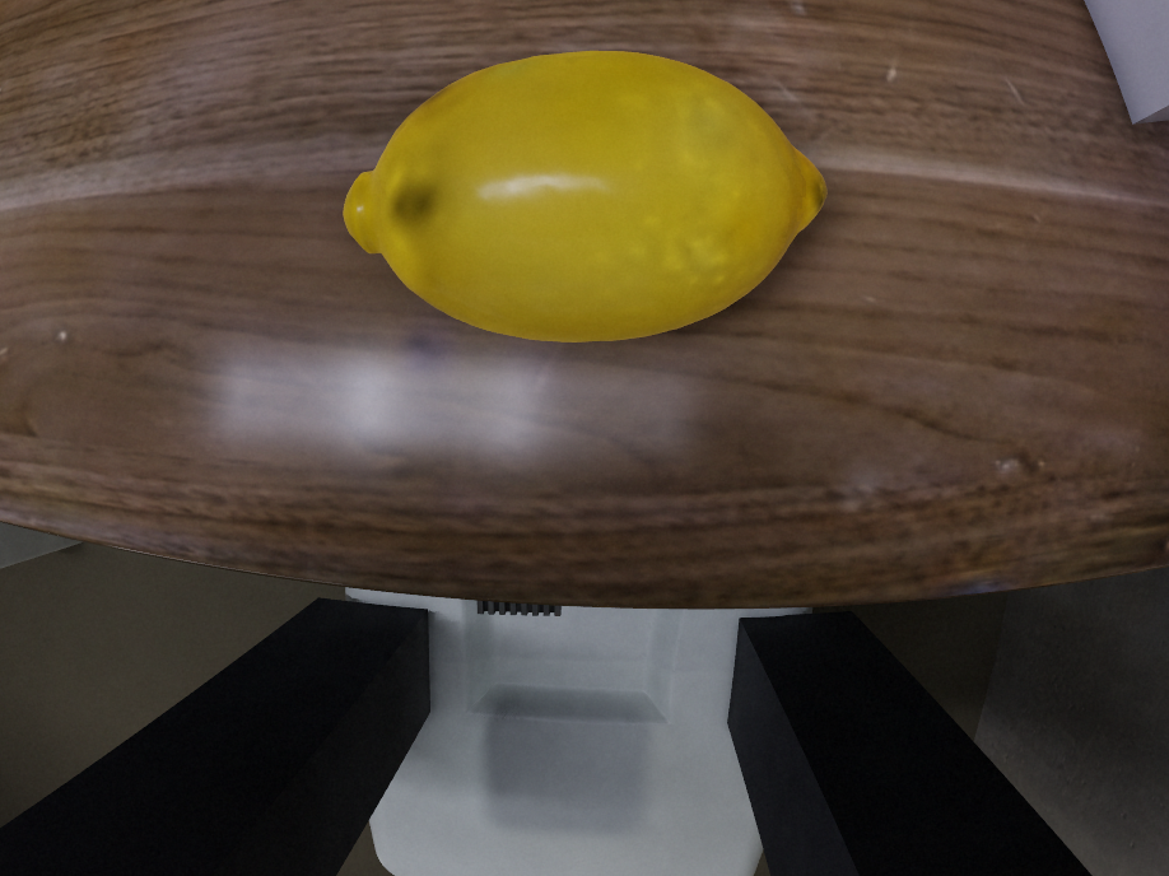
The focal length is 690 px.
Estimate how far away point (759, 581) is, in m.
0.153
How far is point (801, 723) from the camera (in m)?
0.453
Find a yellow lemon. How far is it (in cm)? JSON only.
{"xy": [670, 177], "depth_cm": 10.4}
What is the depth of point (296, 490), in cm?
17.4
